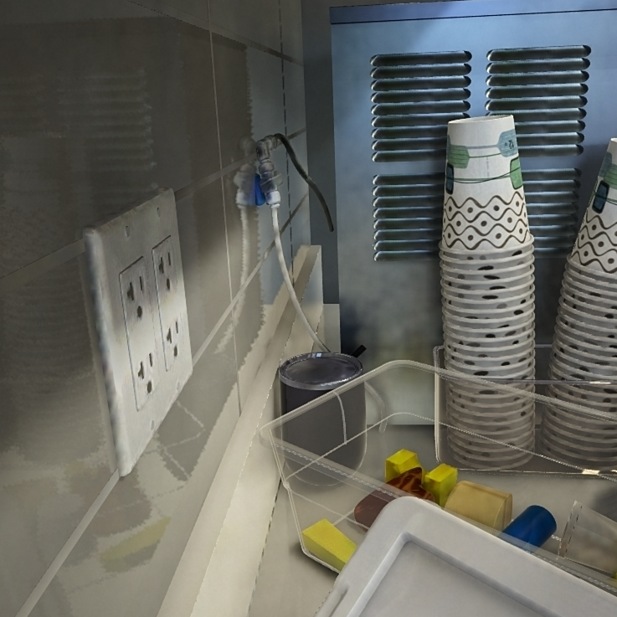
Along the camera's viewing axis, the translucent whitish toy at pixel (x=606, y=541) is 52.0 cm out.
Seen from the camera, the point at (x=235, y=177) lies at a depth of 57.9 cm.
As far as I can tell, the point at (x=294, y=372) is 66.4 cm from the camera.
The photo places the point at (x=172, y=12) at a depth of 40.4 cm.
